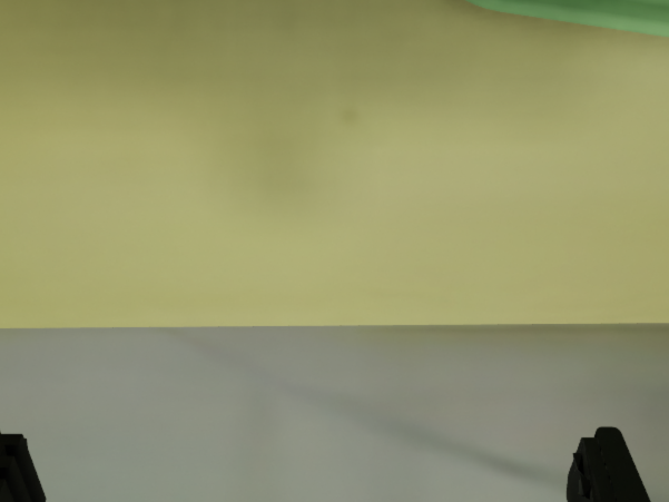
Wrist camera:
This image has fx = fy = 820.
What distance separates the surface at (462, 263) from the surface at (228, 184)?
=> about 0.078 m
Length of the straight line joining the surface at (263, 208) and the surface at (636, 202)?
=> about 0.110 m
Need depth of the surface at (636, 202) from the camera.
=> about 0.239 m
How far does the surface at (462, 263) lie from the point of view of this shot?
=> about 0.259 m
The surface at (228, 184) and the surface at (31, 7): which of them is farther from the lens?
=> the surface at (228, 184)
